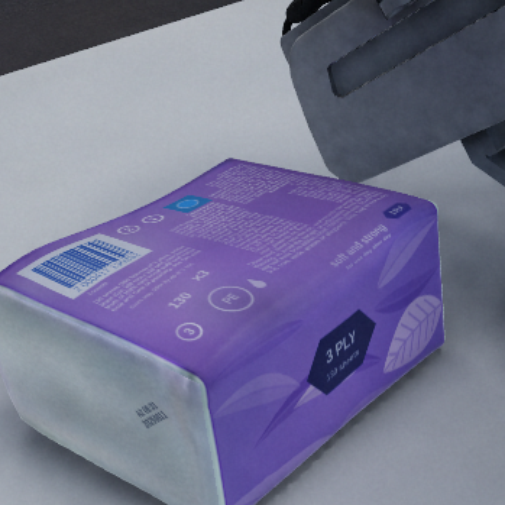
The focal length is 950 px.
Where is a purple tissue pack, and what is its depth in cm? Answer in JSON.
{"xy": [142, 359], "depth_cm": 27.8}
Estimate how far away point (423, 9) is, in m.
0.38
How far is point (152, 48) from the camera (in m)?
0.82
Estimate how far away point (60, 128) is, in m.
0.68
